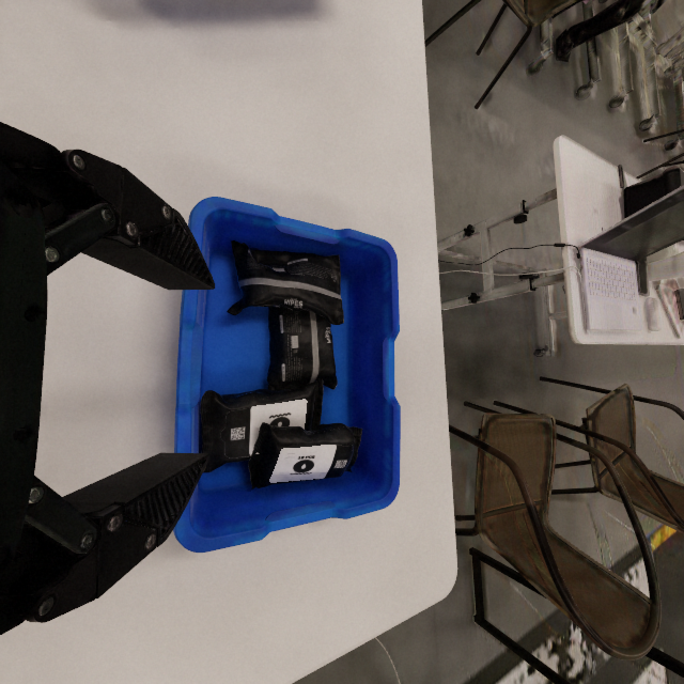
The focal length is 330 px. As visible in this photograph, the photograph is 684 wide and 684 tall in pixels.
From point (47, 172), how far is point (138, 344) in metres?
0.272

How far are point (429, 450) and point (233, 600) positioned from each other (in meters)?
0.321

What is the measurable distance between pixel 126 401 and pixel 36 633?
0.201m

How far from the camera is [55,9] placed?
319mm

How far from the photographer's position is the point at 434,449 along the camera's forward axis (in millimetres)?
521

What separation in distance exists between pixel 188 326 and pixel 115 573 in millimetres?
217

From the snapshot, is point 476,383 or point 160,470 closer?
point 160,470

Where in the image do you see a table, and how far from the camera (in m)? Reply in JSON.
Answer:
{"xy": [590, 176], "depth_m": 0.988}

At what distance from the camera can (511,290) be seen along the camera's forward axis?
3.678ft

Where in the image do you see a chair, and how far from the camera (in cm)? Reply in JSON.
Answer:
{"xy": [509, 463], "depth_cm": 91.7}

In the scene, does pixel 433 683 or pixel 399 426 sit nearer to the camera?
pixel 399 426

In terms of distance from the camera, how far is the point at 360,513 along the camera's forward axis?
35.5 centimetres

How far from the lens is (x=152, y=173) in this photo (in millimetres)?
350

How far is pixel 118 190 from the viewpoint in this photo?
106 mm

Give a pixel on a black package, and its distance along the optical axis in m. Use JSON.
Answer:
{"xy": [308, 336], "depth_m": 0.382}

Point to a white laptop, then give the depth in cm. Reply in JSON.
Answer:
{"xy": [620, 308], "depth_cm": 99.1}

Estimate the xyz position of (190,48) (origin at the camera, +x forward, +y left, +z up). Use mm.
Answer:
(380, 176, 341)

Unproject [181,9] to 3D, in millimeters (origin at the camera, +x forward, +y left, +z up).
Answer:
(378, 186, 385)

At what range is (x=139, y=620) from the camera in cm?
31.5

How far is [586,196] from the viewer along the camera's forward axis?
3.165ft

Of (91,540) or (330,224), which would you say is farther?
(330,224)
